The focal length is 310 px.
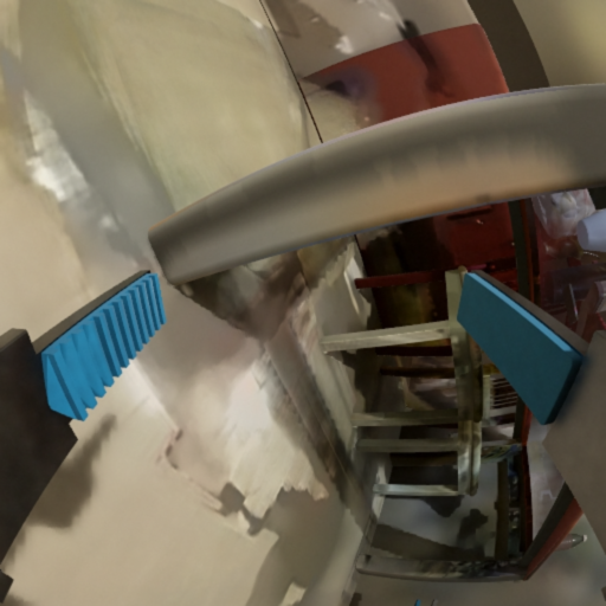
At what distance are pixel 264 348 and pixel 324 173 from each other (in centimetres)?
51.2

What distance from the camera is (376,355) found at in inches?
61.42

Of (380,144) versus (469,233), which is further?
(469,233)

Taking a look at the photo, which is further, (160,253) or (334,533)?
(334,533)

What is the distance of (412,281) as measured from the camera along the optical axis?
123.8cm

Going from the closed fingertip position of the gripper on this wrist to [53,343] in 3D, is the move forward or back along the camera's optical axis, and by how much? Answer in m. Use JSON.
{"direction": "back", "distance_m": 0.042}

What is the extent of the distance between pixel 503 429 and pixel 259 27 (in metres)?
2.509

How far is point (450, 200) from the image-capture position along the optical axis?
0.965 ft

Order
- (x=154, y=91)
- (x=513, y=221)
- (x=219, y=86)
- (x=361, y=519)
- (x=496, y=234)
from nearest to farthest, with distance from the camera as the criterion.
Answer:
(x=154, y=91) → (x=219, y=86) → (x=513, y=221) → (x=361, y=519) → (x=496, y=234)

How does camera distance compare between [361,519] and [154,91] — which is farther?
[361,519]

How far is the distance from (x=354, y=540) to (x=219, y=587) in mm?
822

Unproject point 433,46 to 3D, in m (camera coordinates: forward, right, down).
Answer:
(0.921, 0.568, -1.113)

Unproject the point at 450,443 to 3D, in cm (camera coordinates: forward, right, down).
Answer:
(97.8, 55.2, 52.5)

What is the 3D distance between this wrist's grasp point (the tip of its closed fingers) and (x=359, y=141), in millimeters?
284

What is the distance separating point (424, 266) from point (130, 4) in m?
1.570

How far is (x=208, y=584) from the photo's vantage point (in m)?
0.431

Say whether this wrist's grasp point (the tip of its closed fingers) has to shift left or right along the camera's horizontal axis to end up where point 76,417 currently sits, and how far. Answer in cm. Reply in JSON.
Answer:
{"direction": "left", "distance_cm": 4.8}

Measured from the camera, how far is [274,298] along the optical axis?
2.709ft

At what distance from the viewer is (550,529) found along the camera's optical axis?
51.4 centimetres

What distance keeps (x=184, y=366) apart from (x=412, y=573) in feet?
4.173

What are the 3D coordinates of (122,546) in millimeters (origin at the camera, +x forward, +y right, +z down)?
(324, -291, 393)

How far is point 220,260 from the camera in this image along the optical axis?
453 mm

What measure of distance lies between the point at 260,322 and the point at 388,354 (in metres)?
0.945

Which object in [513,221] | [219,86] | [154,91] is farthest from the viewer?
[513,221]

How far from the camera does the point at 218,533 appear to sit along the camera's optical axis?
500 mm

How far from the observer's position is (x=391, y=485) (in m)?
1.259

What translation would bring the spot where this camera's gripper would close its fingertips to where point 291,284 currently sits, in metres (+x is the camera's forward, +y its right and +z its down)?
(0.831, -0.036, -0.053)
